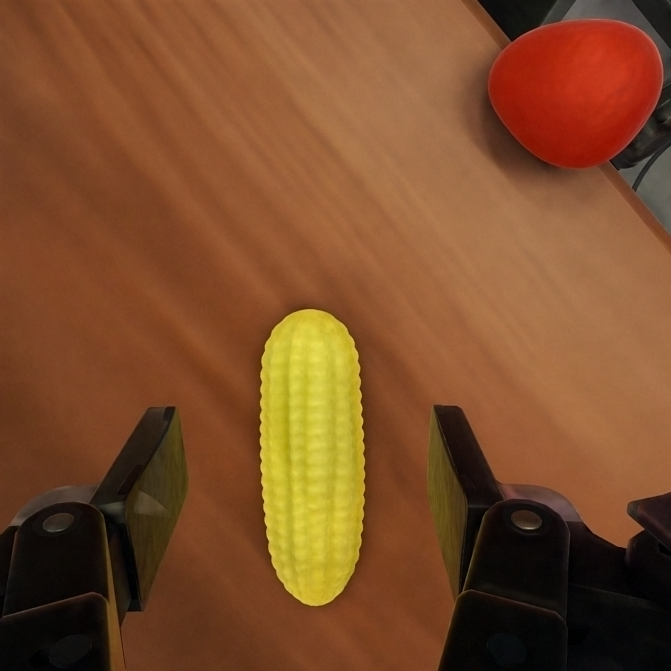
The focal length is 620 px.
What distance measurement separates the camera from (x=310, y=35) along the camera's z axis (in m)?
0.205

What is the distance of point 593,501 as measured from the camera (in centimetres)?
21.2

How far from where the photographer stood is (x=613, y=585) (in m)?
0.083

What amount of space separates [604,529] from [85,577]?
0.613ft

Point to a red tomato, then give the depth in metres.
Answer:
(568, 64), 0.167 metres

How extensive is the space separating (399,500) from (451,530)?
0.109 m

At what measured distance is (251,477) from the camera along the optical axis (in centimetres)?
21.4

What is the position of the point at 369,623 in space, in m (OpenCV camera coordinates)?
(0.012, 0.101, 0.217)

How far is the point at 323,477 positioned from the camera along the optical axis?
0.181 m

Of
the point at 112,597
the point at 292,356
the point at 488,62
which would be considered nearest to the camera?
the point at 112,597

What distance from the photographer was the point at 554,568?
0.079m

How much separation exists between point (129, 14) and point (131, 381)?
0.123 meters

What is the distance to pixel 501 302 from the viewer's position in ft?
0.684

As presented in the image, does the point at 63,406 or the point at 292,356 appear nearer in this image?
the point at 292,356

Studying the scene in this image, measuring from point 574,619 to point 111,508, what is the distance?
0.229 ft

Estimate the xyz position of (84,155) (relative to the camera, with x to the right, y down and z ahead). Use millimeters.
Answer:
(-85, -61, 209)

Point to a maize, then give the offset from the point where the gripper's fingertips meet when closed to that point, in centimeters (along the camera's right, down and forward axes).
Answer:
(328, 405), offset (0.4, -0.2, 4.4)

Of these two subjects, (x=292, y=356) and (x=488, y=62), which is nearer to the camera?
(x=292, y=356)

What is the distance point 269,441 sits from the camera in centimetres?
18.7
